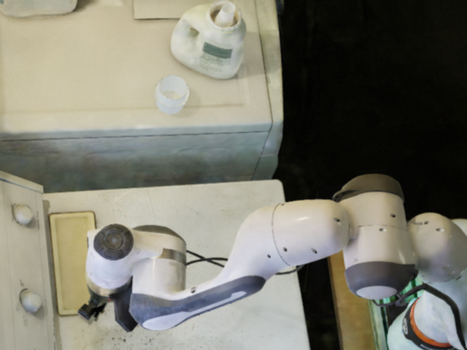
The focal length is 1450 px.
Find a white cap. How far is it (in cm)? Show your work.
Pixel: (176, 95)
Edges: (157, 107), (184, 80)
Size in the image = sqrt((184 - 157)^2 + (107 - 80)^2) = 38 px
Physical size: about 8.0 cm
Depth = focal length * physical size / size in the image = 1450 * 8.0 / 38 = 305.3 cm
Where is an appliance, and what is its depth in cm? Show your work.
Pixel: (268, 36)
Edges: (271, 29), (271, 156)
Size in the image = 156 - 29 = 127 px
Physical size: about 27.2 cm
Depth = focal length * physical size / size in the image = 1450 * 27.2 / 127 = 310.6 cm
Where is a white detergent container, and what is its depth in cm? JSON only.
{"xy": [201, 51], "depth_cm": 296.7}
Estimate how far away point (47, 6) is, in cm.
302.2
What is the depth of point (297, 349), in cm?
289.4
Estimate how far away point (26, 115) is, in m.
2.959
